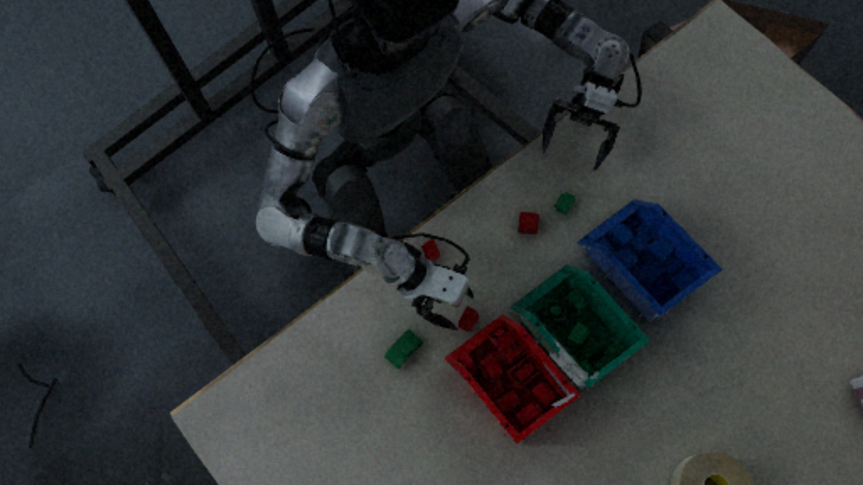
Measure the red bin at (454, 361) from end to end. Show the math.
Physical span ≈ 17.7 cm
Edges: (475, 334), (547, 420)
Span in pixels = √((547 − 475)² + (420 − 334)²) = 112 px
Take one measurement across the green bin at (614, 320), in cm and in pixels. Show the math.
Physical span ≈ 18.0 cm
Edges: (543, 281), (615, 367)
Span in pixels = √((615 − 543)² + (367 − 281)²) = 112 px
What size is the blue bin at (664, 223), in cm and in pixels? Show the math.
Physical span ≈ 13.4 cm
Edges: (614, 284), (683, 229)
Span in pixels = √((683 − 614)² + (284 − 229)²) = 88 px
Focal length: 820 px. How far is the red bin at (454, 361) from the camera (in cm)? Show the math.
Depth = focal length × physical span / span in pixels = 820 × 17.7 / 112 = 129.6 cm
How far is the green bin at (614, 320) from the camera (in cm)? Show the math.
Depth = focal length × physical span / span in pixels = 820 × 18.0 / 112 = 131.8 cm
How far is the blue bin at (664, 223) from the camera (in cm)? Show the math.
Depth = focal length × physical span / span in pixels = 820 × 13.4 / 88 = 124.9 cm
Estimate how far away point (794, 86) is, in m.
1.368
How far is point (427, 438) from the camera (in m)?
1.293
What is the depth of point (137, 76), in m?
2.493
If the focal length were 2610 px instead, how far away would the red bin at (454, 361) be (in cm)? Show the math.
Depth = focal length × physical span / span in pixels = 2610 × 17.7 / 112 = 412.5 cm
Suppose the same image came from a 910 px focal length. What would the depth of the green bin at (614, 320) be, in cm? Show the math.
Depth = focal length × physical span / span in pixels = 910 × 18.0 / 112 = 146.2 cm
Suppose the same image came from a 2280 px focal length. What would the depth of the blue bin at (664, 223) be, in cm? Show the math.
Depth = focal length × physical span / span in pixels = 2280 × 13.4 / 88 = 347.2 cm
